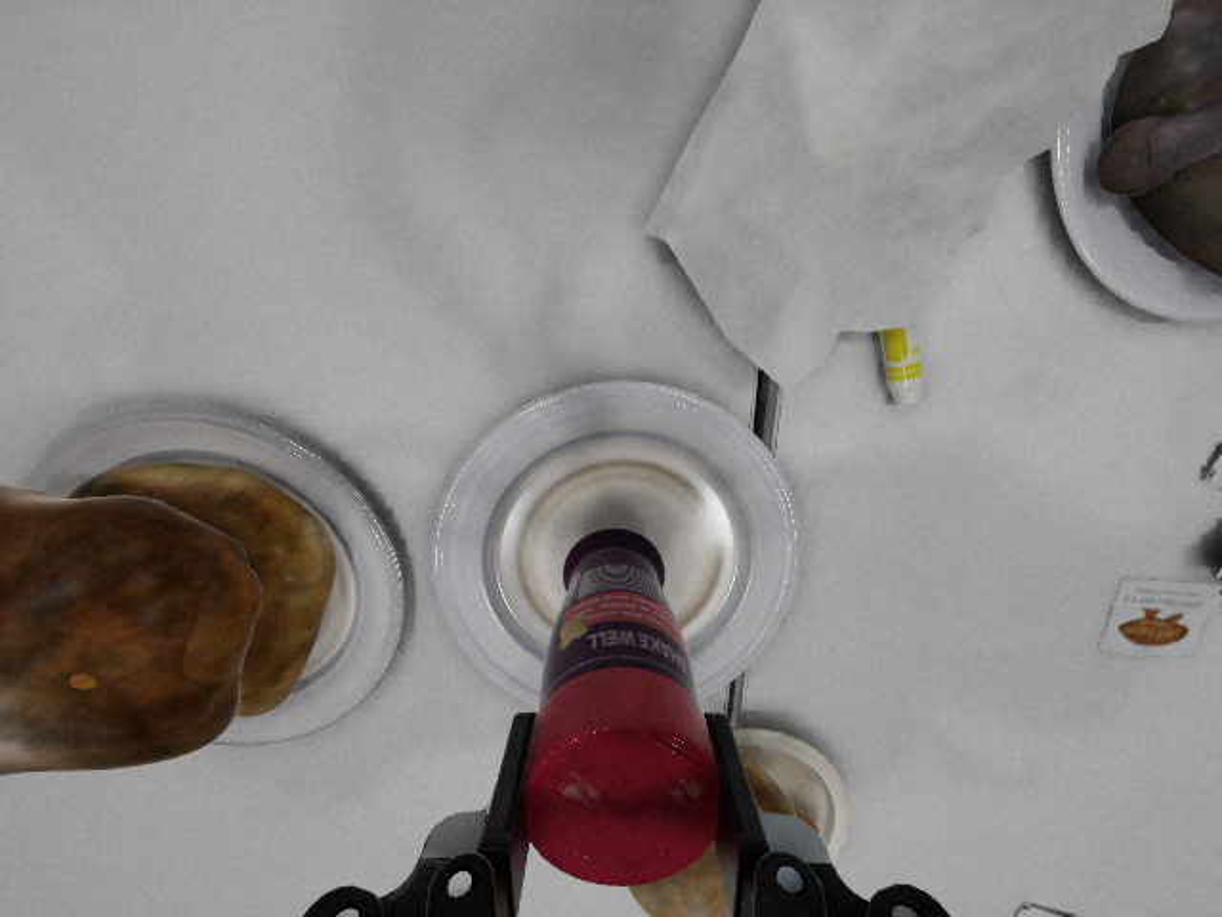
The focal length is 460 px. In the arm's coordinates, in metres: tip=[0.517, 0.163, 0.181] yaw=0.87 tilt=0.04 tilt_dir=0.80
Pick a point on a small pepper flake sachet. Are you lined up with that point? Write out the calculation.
Small pepper flake sachet: at (1179, 625)
Spot straight below the gripper: (609, 572)
Offset right in the image: about 0.333 m
Offset up in the image: about -0.052 m
Image right, in the arm's axes = (cos(yaw), sin(yaw)) = (cos(0.87), sin(0.87)) = (0.645, 0.764)
Image up, in the arm's axes = (-sin(yaw), cos(yaw)) = (-0.764, 0.645)
Move = offset right * image right + offset up * image up = 0.333 * (0.645, 0.764) + (-0.052) * (-0.764, 0.645) = (0.255, 0.221) m
Goal = tip + move = (0.517, 0.163) + (0.255, 0.221) = (0.772, 0.384) m
Length of the move = sqrt(0.255^2 + 0.221^2) = 0.337 m
Lined up (within 0.02 m)? 0.337 >= 0.02, so no
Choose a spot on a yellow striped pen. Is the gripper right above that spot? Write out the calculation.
Yellow striped pen: at (904, 356)
Spot straight below the gripper: (609, 572)
Offset right in the image: about 0.136 m
Offset up in the image: about 0.102 m
Image right, in the arm's axes = (cos(yaw), sin(yaw)) = (cos(0.87), sin(0.87)) = (0.645, 0.764)
Image up, in the arm's axes = (-sin(yaw), cos(yaw)) = (-0.764, 0.645)
Move = offset right * image right + offset up * image up = 0.136 * (0.645, 0.764) + 0.102 * (-0.764, 0.645) = (0.010, 0.170) m
Goal = tip + move = (0.517, 0.163) + (0.010, 0.170) = (0.527, 0.333) m
Length of the move = sqrt(0.010^2 + 0.170^2) = 0.170 m
Lined up (within 0.02 m)? 0.170 >= 0.02, so no
